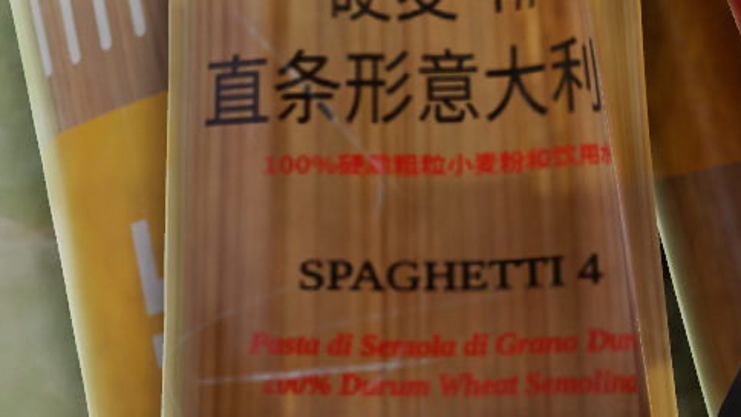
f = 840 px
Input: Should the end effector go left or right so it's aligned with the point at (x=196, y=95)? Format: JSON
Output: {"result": "left"}
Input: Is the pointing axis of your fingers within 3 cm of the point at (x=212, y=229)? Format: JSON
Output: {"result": true}
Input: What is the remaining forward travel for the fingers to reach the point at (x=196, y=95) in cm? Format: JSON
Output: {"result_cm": 3.2}
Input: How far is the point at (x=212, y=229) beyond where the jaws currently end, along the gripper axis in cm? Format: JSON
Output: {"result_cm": 2.0}
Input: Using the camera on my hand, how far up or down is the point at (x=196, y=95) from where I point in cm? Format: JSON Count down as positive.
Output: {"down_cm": -2.0}
